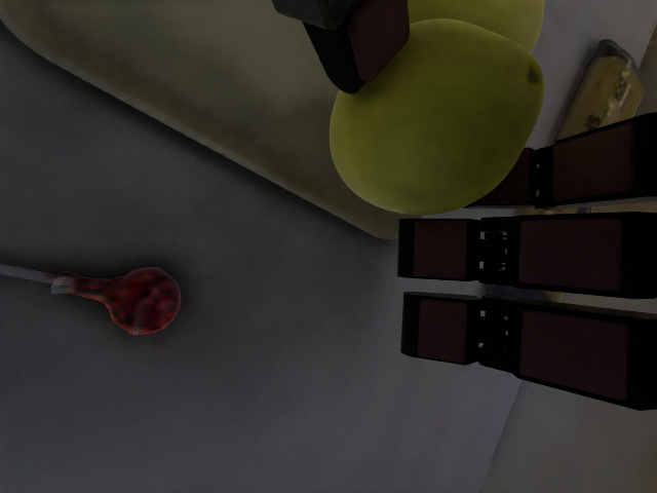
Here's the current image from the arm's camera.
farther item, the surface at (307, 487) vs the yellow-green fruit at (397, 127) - The surface at (307, 487).
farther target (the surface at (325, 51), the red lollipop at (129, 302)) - The red lollipop at (129, 302).
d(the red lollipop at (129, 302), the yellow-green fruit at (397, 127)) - 11.5 cm.
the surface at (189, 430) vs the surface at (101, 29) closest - The surface at (101, 29).
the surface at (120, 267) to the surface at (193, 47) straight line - 9.9 cm.
